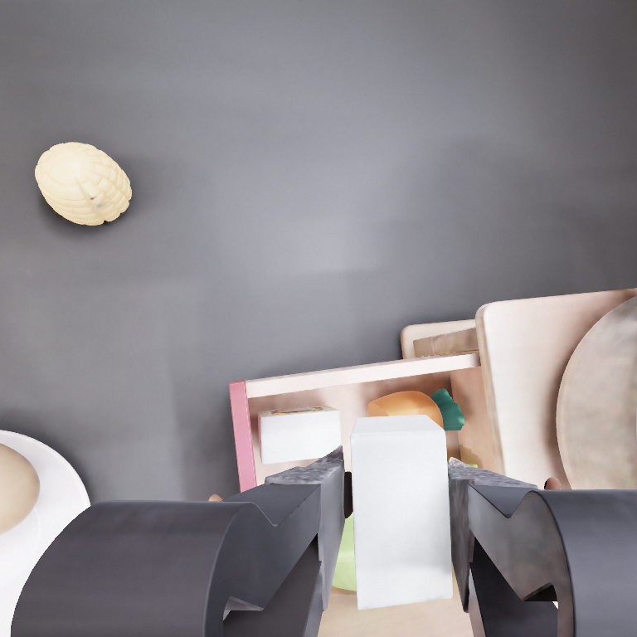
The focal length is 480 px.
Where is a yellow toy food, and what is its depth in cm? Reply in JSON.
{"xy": [68, 173], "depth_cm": 21.0}
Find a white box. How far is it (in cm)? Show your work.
Position in the image: (410, 536)
Edge pixels: (397, 415), (404, 603)
Apparent span = sqrt((404 - 397)^2 + (603 - 415)^2) = 188 px
Physical span: about 4.3 cm
Depth = focal length * physical span / apparent span = 480 * 4.3 / 188 = 11.0 cm
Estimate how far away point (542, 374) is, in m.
0.189
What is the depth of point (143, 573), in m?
0.046
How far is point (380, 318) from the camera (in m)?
0.287
